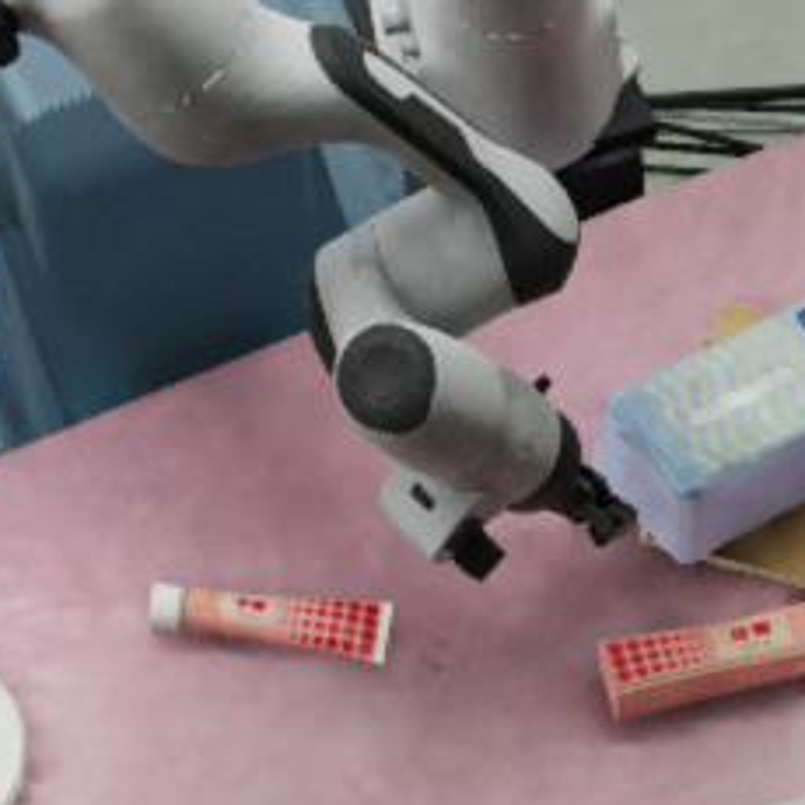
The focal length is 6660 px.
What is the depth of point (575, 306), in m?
4.694
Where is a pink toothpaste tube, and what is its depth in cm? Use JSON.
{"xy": [337, 624], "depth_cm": 453.8}
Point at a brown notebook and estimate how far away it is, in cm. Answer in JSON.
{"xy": [799, 558], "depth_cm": 455.5}
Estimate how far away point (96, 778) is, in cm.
449.2
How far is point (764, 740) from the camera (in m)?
4.492
